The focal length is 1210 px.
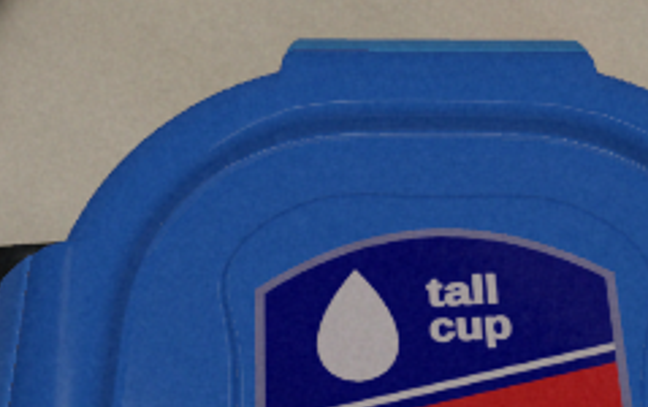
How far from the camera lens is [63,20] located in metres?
0.34

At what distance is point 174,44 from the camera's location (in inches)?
13.19

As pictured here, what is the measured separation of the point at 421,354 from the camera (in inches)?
4.64

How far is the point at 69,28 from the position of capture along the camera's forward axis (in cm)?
33.9

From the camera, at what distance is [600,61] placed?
1.070 ft

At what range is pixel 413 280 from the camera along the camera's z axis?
0.12 m

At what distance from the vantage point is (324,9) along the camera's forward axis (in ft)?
1.10

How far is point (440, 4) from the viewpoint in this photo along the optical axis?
0.34 meters

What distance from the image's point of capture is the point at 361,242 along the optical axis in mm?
124
